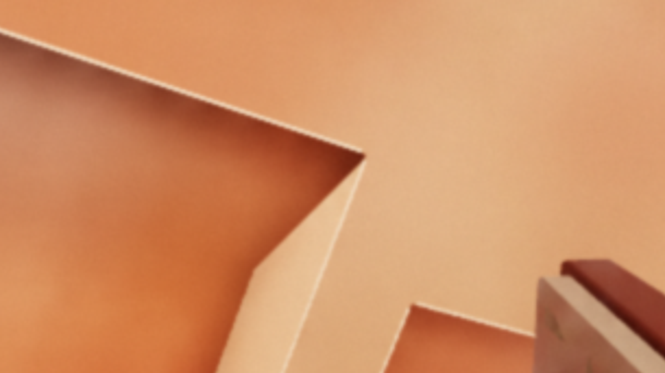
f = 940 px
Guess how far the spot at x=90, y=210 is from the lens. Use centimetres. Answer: 16.7
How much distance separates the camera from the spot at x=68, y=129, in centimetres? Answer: 16.2
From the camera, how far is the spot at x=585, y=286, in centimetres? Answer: 6.5
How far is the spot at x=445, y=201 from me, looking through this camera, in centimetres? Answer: 16.2
